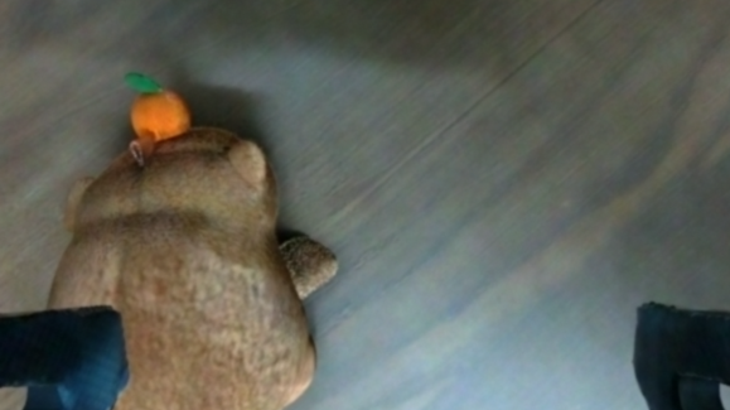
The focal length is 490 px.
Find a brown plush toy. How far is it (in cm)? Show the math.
Location: (185, 298)
Edges: (58, 258), (305, 310)
Size in the image = sqrt((305 - 58)^2 + (310 - 258)^2) = 252 px
True size: about 7.9 cm
Depth = focal length * true size / size in the image = 490 * 7.9 / 252 = 15.4 cm
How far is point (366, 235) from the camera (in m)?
0.215
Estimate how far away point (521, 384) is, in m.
0.209
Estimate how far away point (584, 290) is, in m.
0.211
